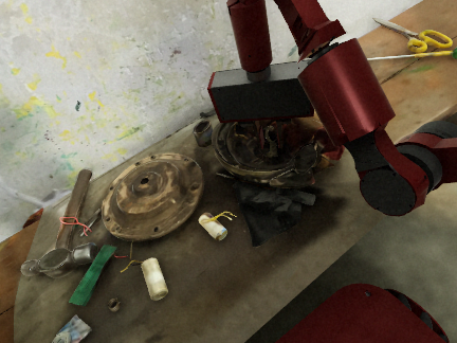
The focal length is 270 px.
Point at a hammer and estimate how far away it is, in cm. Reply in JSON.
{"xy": [66, 259], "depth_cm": 49.2}
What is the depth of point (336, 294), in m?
0.54
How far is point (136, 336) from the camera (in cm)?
41.1
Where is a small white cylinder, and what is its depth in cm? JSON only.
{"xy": [204, 219], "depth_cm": 47.9}
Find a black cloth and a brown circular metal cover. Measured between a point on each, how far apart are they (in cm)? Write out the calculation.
Black cloth: pixel (278, 217), depth ~ 47.2 cm
Brown circular metal cover: pixel (143, 187), depth ~ 52.3 cm
Difference across the image ~ 25.7 cm
Depth difference = 52.3 - 47.2 = 5.1 cm
Straight-line distance = sqrt(difference across the image**2 + depth difference**2) = sqrt(25.7**2 + 5.1**2) = 26.2 cm
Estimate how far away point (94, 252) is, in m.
0.51
